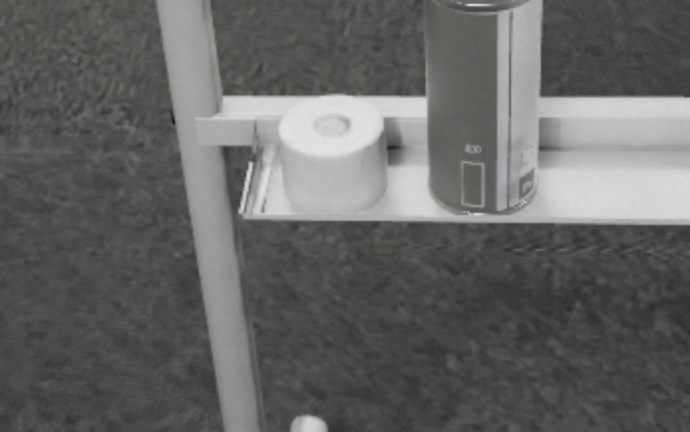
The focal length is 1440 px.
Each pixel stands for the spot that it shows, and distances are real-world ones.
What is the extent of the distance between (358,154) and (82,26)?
1.550 m

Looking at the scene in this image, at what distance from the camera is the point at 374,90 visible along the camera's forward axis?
211.4 cm

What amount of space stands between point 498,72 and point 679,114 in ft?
0.502

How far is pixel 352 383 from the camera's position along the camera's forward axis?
5.450 ft

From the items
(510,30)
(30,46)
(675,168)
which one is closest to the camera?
(510,30)

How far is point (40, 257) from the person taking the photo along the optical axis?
1.861 meters

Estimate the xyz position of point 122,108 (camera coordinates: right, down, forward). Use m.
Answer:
(-0.327, -0.158, 2.112)

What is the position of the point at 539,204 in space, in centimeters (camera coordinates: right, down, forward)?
(11.5, -0.7, 85.2)

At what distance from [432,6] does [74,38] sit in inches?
62.16

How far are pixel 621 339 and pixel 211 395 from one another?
0.480 metres

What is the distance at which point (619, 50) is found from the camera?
2.162m

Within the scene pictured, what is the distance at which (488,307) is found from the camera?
68.74 inches

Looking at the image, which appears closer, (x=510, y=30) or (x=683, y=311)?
(x=510, y=30)

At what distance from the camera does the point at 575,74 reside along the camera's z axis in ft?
6.951

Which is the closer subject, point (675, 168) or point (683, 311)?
point (675, 168)

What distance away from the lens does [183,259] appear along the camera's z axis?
1.843 m

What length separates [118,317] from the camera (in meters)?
1.767
